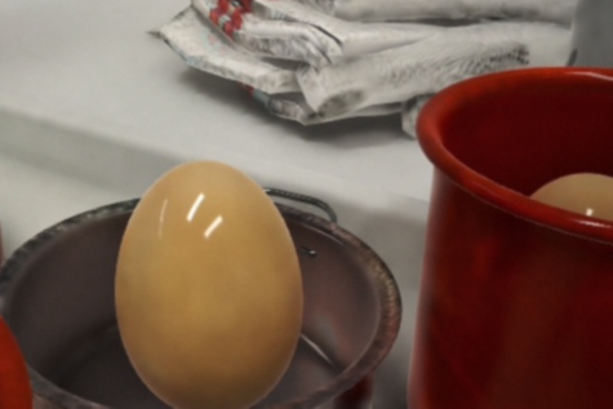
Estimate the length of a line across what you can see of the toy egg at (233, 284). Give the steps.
Real span ~ 4.3 cm
Edge pixels: (114, 284), (301, 284)
Span in pixels = 301 - 114 = 187 px
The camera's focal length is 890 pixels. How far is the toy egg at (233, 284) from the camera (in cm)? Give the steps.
Distance from the camera = focal length * real span / span in pixels = 890 * 4.3 / 187 = 20.5 cm
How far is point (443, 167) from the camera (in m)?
0.176
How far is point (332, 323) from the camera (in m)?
0.244
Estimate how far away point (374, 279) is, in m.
0.217
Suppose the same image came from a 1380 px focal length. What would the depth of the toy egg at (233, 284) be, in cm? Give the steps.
Distance from the camera = focal length * real span / span in pixels = 1380 * 4.3 / 187 = 31.7 cm
